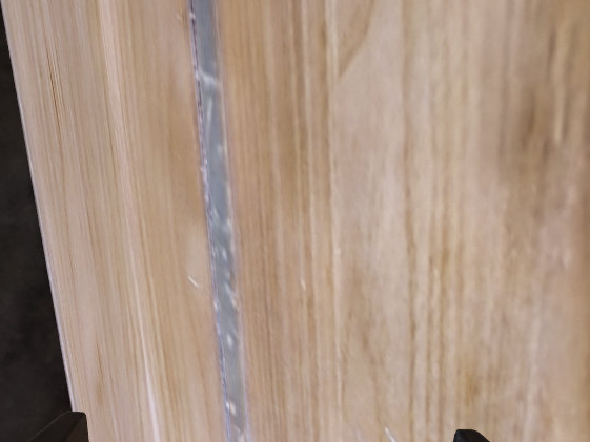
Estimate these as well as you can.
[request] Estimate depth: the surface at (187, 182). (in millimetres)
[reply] 326mm
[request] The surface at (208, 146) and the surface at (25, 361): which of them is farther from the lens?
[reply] the surface at (25, 361)
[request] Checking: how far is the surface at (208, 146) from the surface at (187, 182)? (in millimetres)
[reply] 30mm
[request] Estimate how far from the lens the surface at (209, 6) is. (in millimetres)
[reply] 276mm
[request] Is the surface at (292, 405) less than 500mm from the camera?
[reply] yes
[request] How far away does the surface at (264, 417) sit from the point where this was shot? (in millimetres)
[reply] 321mm
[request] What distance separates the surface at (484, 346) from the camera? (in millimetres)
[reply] 206mm
